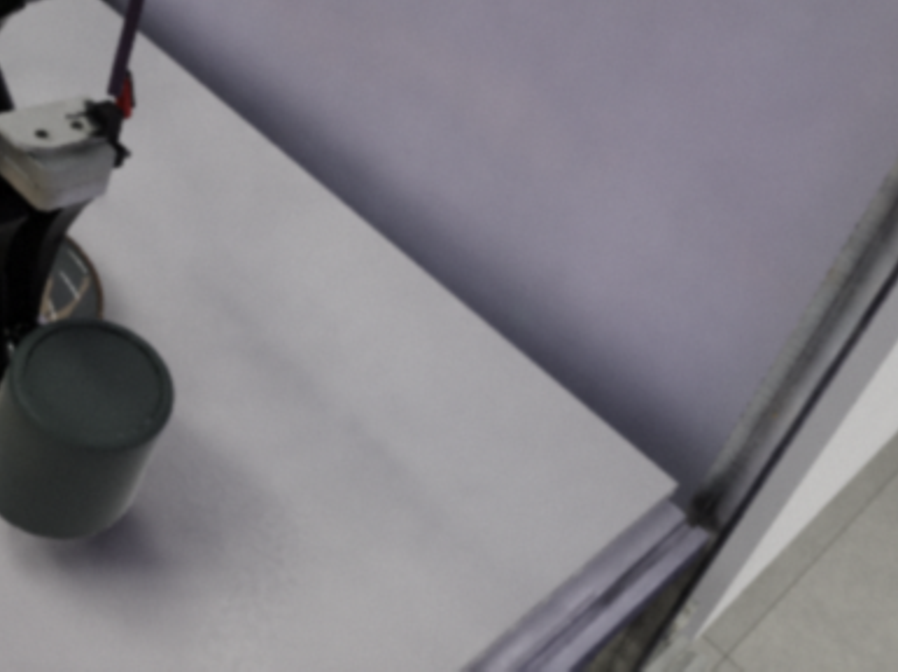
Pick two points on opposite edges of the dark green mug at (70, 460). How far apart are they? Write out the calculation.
Real span ≈ 11.9 cm
Opposite edges: (62, 538), (86, 317)
Span in the image = √((86 − 62)² + (538 − 317)²) = 222 px
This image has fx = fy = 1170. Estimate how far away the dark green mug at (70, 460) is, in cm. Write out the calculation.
Depth = focal length × real span ÷ span in the image = 1170 × 11.9 ÷ 222 = 62.7 cm
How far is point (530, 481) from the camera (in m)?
0.759
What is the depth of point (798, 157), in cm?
66.9
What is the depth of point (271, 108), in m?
1.023
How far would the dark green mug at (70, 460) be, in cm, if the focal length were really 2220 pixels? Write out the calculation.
Depth = focal length × real span ÷ span in the image = 2220 × 11.9 ÷ 222 = 119.0 cm
